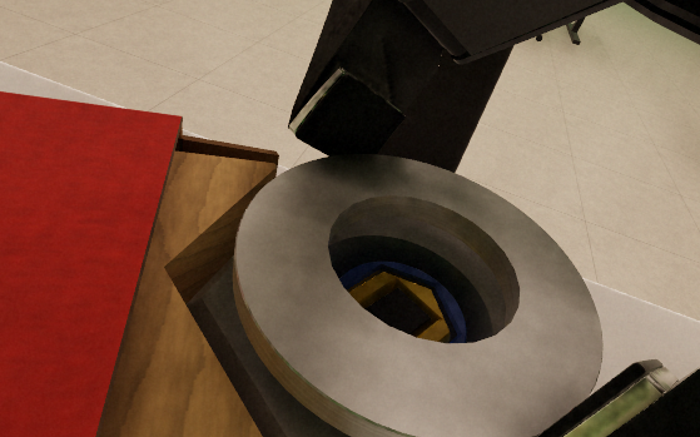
Operator: Which one is farther, camera-wise: the washer seen at (x=511, y=390) or the spot at pixel (x=670, y=23)?
Robot: the spot at pixel (x=670, y=23)
Operator: Which one is farther, camera-wise: the spot at pixel (x=231, y=281) or the spot at pixel (x=358, y=331)?
Robot: the spot at pixel (x=231, y=281)
Operator: Which one is farther, camera-wise: the spot at pixel (x=302, y=291) or the spot at pixel (x=405, y=162)?
Robot: the spot at pixel (x=405, y=162)
